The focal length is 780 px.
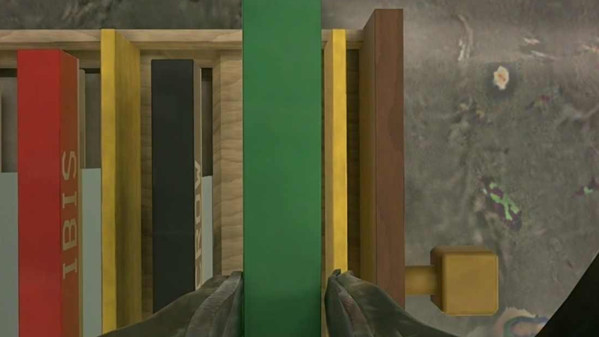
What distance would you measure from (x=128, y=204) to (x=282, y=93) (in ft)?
0.44

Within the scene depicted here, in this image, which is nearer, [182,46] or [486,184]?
[182,46]

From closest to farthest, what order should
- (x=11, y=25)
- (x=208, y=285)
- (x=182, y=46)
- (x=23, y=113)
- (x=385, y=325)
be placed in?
1. (x=385, y=325)
2. (x=208, y=285)
3. (x=23, y=113)
4. (x=182, y=46)
5. (x=11, y=25)

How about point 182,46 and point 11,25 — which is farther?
point 11,25

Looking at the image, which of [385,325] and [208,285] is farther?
[208,285]

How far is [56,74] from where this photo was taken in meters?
0.22

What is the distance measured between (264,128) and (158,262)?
113 mm

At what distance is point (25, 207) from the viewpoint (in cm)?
21.9

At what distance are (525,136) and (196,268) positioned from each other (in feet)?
0.49

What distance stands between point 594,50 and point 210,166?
0.16 metres

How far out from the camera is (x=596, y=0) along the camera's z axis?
305 mm

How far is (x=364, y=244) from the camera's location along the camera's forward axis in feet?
0.82

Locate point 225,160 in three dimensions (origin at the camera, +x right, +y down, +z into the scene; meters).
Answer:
(-0.025, -0.003, 0.262)

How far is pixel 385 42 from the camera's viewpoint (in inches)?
8.62

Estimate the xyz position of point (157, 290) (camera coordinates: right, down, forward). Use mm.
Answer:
(-40, 34, 220)

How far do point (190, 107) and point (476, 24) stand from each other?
0.14 metres

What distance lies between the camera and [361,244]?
259 millimetres

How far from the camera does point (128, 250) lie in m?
0.24

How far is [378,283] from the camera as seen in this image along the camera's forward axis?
0.719 ft

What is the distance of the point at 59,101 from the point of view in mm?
219

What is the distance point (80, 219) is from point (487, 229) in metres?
0.16

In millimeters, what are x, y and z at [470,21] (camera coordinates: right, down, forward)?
(67, -58, 304)

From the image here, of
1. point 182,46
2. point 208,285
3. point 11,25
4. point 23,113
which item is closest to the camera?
point 208,285
